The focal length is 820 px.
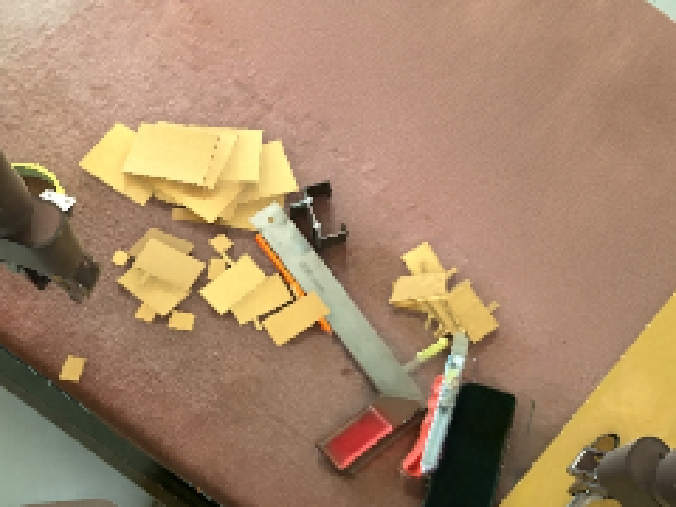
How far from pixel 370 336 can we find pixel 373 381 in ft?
0.172

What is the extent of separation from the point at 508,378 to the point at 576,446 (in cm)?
11.2

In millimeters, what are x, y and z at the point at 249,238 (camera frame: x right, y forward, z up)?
(-97, 1009, 19)

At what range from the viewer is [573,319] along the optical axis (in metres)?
0.995

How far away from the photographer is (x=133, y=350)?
0.954 metres

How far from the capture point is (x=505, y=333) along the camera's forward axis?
3.228 ft

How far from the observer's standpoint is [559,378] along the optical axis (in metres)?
0.967

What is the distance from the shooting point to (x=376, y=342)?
3.170ft

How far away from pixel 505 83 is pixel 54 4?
1.874ft

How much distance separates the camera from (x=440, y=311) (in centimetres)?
98.2

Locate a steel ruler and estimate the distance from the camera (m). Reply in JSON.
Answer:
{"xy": [302, 263], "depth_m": 0.994}

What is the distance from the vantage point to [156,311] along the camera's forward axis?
966 millimetres

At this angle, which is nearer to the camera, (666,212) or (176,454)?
(176,454)

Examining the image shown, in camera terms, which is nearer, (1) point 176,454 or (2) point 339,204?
(1) point 176,454

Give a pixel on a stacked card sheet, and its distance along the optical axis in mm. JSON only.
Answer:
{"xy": [268, 170], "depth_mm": 1036}

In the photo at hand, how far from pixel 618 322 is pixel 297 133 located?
1.544ft

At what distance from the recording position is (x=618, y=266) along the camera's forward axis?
3.364 feet

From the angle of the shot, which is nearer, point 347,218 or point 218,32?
point 347,218

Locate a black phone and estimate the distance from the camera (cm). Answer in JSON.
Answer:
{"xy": [483, 426], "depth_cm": 92.8}

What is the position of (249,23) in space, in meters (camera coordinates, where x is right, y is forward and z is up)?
(-0.109, 1.115, 0.300)

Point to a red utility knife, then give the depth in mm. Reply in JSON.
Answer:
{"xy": [429, 437], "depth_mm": 914}
